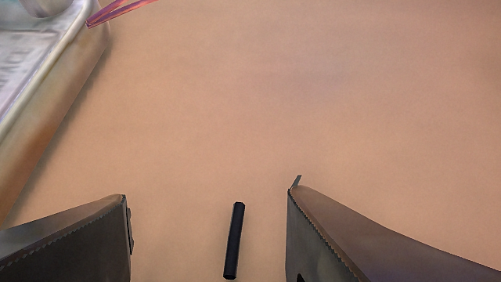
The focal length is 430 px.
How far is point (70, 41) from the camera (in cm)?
13.2
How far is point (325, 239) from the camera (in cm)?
4.7
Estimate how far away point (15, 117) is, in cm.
11.1
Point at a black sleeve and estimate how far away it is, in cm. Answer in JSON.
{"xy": [229, 255], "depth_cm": 9.5}
